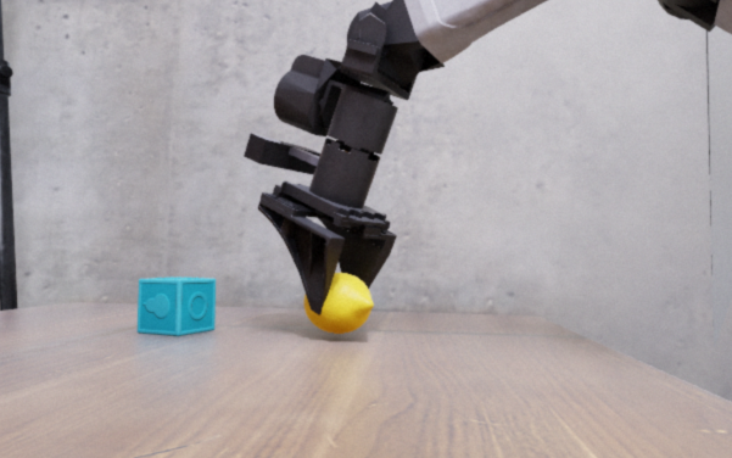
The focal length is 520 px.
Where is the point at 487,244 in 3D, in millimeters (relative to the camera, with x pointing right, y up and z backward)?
(183, -23, -790)

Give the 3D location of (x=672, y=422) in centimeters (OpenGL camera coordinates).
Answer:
(15.1, -9.5, -25.9)

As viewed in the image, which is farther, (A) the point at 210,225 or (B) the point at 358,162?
(A) the point at 210,225

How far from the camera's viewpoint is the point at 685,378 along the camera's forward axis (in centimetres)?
74.7

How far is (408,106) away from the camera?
0.819m

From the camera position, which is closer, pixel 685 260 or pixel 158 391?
pixel 158 391

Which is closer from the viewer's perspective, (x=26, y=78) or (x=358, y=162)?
(x=358, y=162)

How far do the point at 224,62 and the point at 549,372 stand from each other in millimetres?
711

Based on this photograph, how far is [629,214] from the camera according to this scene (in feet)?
2.530

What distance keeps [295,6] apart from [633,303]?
0.692m

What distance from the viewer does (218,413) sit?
0.840 feet

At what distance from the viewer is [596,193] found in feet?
2.554

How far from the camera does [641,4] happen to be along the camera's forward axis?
0.791 meters

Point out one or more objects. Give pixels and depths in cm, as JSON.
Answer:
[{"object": "yellow lemon", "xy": [341, 308], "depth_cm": 48.2}, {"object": "teal block", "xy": [183, 308], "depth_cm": 50.4}]

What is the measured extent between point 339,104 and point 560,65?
0.458 meters

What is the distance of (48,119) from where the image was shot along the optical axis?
0.885 meters

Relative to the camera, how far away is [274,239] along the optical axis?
0.827 m

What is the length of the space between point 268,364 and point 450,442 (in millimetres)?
188
